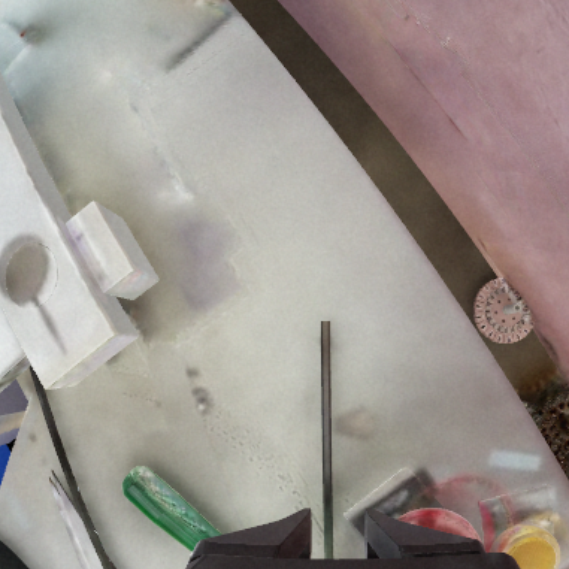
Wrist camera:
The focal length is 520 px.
distance the point at (3, 550) and the green screwdriver located at (187, 518)
Answer in centimetres. Straight line: 9.7cm.
Find the depth of the green screwdriver located at (187, 518). Answer in centimetres. It's 17.6cm away.
is the point at (3, 550) behind the point at (556, 426) depth-wise
Reply YES or NO. NO
I want to know how far the pinkish toothed disc located at (490, 294) is from the camera. Answer in centimetres. Its depth is about 93.5cm.
